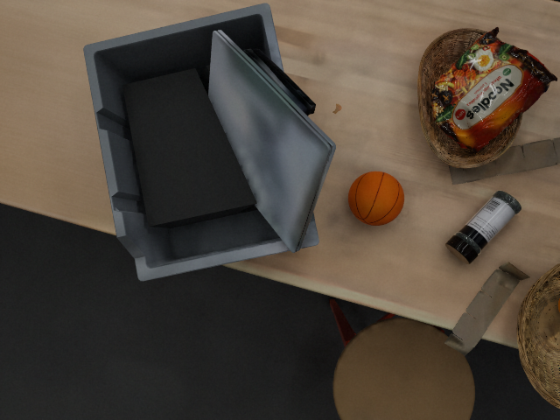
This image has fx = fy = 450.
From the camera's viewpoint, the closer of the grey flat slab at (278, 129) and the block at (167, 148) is the grey flat slab.
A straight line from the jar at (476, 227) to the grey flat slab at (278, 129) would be 37.3 cm long.
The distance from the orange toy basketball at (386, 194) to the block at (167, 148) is 34.3 cm.
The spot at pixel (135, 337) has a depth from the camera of 180.1 cm.
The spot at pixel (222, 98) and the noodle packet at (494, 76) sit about 42.0 cm from each other.
